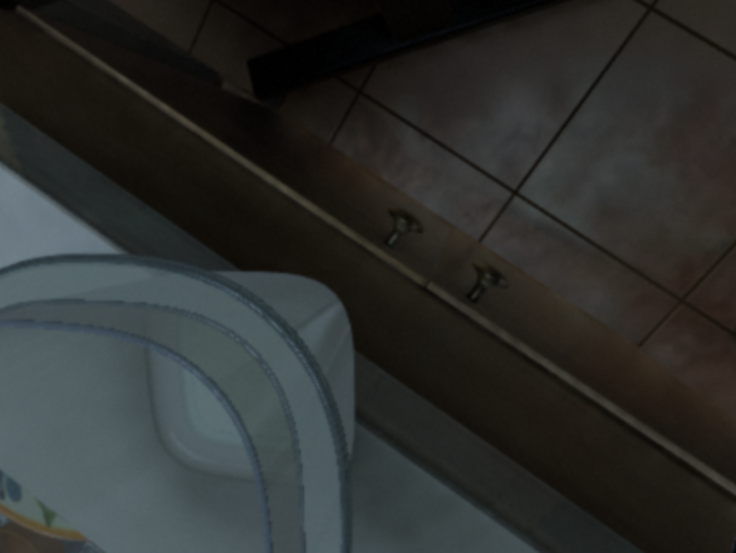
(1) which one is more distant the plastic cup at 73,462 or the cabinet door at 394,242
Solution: The cabinet door.
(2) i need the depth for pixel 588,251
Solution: About 96.8 centimetres.
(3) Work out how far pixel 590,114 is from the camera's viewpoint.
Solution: About 93.5 centimetres.
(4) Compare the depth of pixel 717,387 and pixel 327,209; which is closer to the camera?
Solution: Pixel 327,209.
